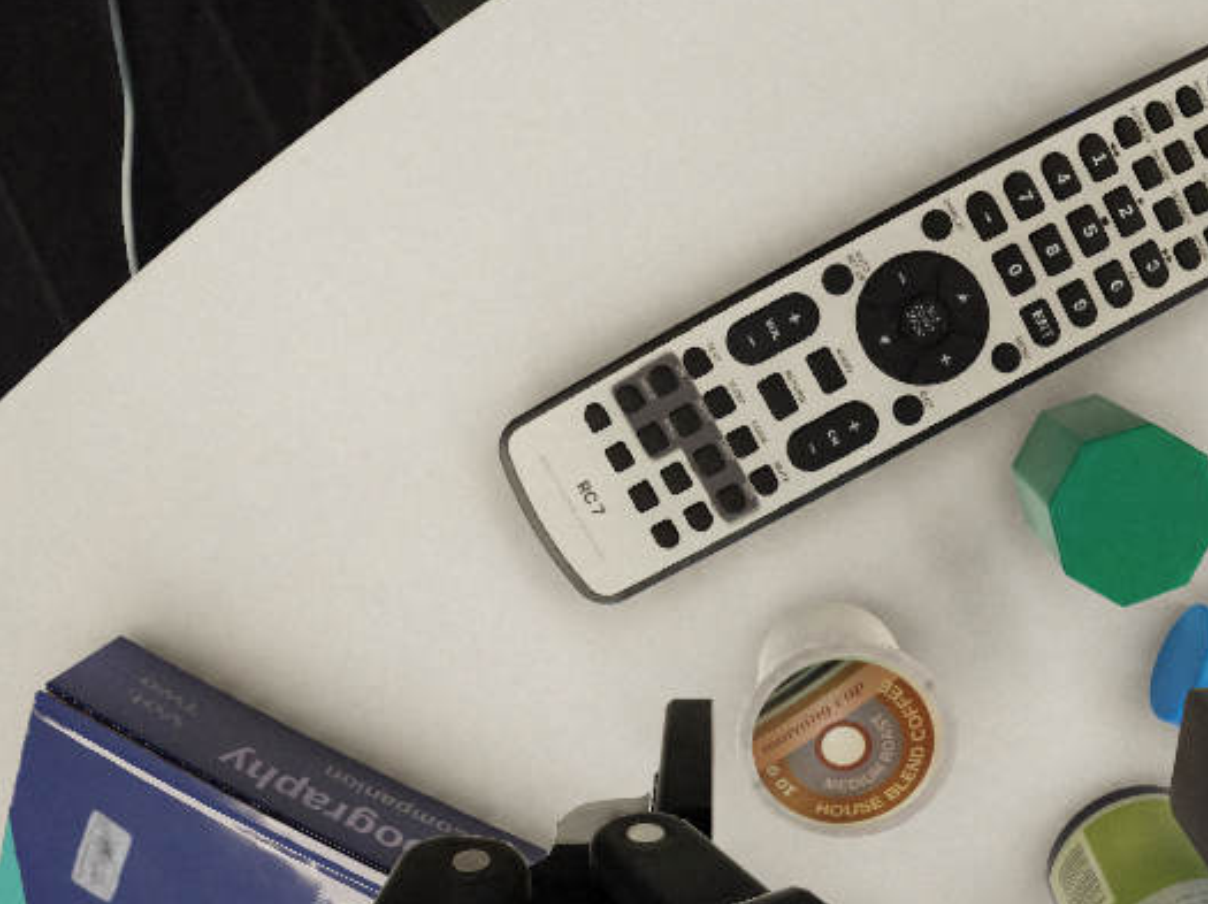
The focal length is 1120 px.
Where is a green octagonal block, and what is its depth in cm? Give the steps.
Pixel: (1073, 472)
Edges: (1068, 576), (1155, 425)
Span in the image = √((1155 − 1068)² + (576 − 425)²) = 174 px
True span ≈ 3.7 cm
Distance from the camera = focal length × true span ÷ span in the image = 1120 × 3.7 ÷ 174 = 23.8 cm
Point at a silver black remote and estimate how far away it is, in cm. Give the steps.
Pixel: (861, 313)
Edges: (862, 220), (968, 418)
Span in the image = √((968 − 862)² + (418 − 220)²) = 225 px
True span ≈ 5.0 cm
Distance from the camera = focal length × true span ÷ span in the image = 1120 × 5.0 ÷ 225 = 24.9 cm
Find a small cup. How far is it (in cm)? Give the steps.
Pixel: (845, 728)
Edges: (762, 804), (910, 655)
Span in the image = √((910 − 762)² + (804 − 655)²) = 210 px
True span ≈ 4.7 cm
Distance from the camera = focal length × true span ÷ span in the image = 1120 × 4.7 ÷ 210 = 25.1 cm
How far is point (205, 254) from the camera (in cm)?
26.8
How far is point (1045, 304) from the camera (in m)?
0.238
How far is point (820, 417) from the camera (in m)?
0.248
